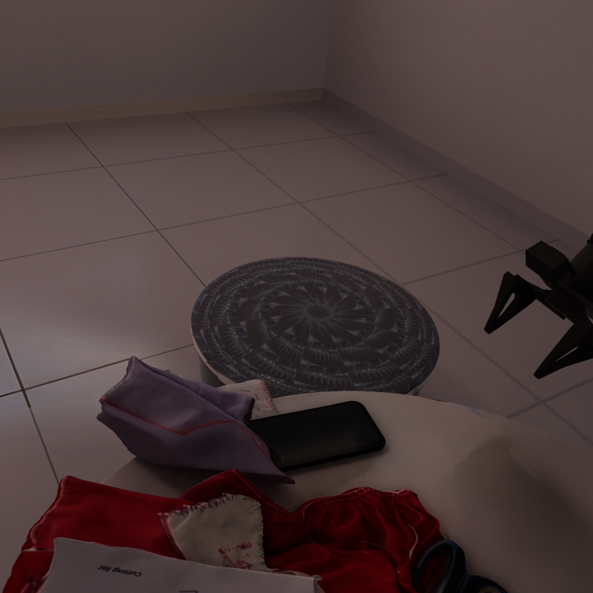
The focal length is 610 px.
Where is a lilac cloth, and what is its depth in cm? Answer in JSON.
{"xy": [146, 420], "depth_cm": 61.9}
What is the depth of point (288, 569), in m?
0.539
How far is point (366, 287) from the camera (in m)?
1.534
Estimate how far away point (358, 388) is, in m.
1.253
